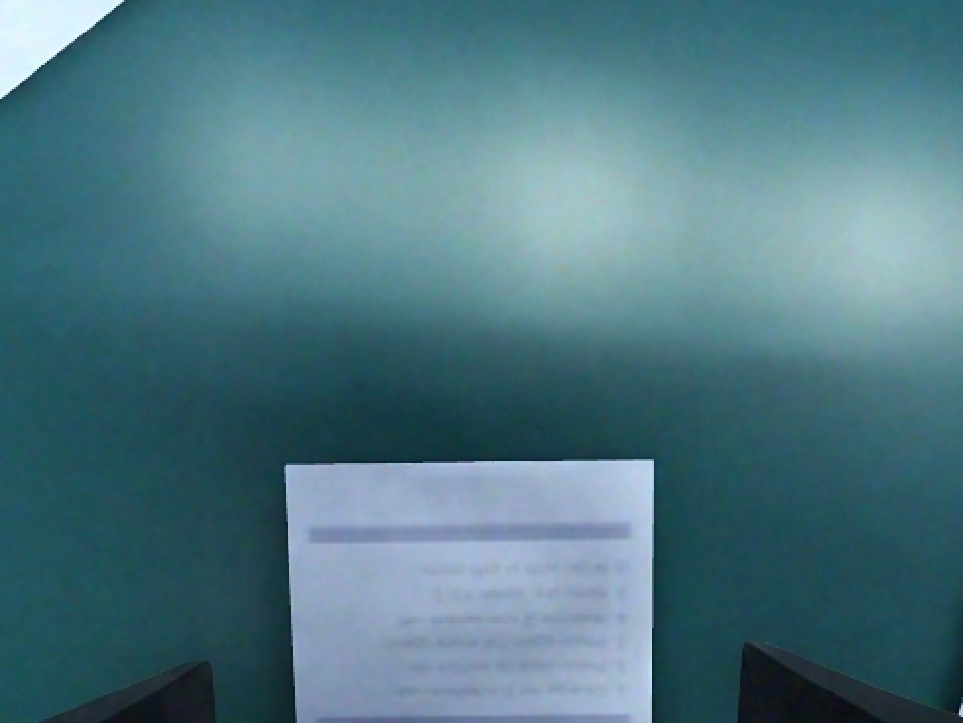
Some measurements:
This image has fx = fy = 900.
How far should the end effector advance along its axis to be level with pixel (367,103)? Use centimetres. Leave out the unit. 2.6
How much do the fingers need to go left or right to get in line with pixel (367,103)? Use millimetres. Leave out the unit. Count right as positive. -16
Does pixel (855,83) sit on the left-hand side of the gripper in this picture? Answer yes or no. No.
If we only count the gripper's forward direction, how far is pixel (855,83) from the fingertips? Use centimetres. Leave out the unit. 2.6
